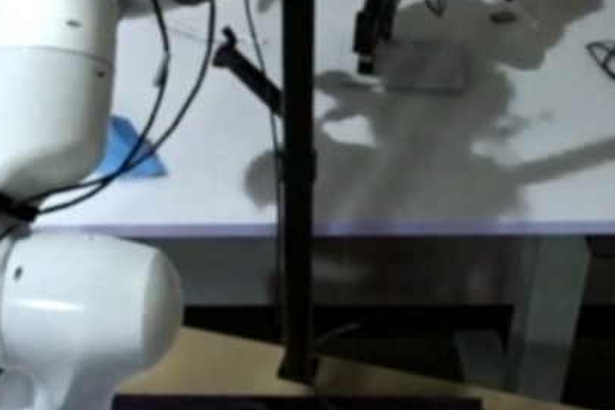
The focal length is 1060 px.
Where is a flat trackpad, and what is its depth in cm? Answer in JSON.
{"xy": [415, 68], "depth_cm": 144.3}
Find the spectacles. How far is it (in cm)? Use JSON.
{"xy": [611, 46], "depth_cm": 146.2}
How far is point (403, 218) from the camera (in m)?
1.189
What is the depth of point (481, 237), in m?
2.147
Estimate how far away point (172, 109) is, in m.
1.406
